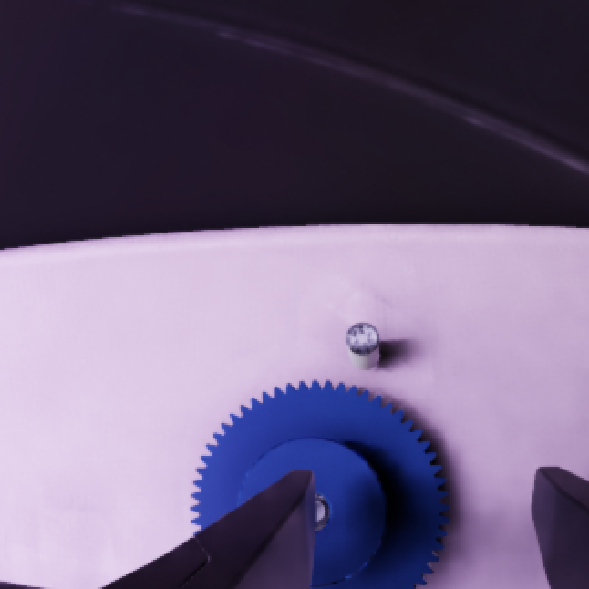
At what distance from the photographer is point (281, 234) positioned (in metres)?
0.163

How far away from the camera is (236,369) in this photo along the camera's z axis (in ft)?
0.500

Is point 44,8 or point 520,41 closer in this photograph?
point 520,41

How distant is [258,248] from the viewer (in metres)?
0.163

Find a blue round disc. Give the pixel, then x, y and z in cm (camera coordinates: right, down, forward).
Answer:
(361, 484), at (1.4, 4.0, 11.8)

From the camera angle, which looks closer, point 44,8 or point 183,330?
point 183,330

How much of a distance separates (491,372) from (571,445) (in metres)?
0.029

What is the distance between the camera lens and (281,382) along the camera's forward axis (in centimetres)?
14.9

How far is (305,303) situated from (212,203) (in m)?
0.048

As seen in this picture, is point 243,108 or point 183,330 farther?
point 243,108

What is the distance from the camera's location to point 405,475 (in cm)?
12.7

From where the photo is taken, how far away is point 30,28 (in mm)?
224

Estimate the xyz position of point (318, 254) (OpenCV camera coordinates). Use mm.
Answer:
(6, -11, 160)

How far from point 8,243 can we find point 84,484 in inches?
3.52

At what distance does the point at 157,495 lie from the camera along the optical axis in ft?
0.475

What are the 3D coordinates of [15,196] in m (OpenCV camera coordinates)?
(-0.101, -0.037, 0.193)

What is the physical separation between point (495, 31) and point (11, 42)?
20.0 centimetres

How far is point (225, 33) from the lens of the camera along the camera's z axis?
0.662ft
